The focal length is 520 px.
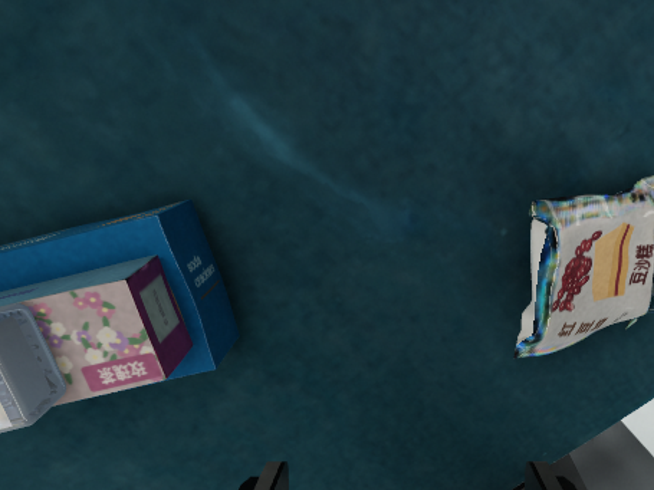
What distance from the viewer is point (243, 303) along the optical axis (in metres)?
0.365

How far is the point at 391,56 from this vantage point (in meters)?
0.310

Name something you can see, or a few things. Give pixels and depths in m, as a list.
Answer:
- white snack packet (579, 256): 0.283 m
- long blue snack box (111, 237): 0.311 m

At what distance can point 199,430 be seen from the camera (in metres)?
0.398

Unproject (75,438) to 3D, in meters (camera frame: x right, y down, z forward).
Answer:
(-0.181, 0.146, 0.413)

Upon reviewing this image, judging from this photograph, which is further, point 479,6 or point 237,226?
point 237,226

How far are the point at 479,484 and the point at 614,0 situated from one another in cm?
34.4

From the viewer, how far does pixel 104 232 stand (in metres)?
0.311

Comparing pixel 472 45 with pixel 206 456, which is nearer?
pixel 472 45

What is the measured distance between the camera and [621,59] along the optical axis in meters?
0.292

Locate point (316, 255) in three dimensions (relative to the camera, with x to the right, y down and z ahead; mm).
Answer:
(-3, 7, 349)

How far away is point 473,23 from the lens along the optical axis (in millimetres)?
299

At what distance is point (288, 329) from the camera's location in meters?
0.367

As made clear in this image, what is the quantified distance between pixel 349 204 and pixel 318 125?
0.172ft

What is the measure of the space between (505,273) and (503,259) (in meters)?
0.010

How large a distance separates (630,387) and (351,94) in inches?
11.09

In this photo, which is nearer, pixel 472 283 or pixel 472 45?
pixel 472 45

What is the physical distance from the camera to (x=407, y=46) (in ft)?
1.008
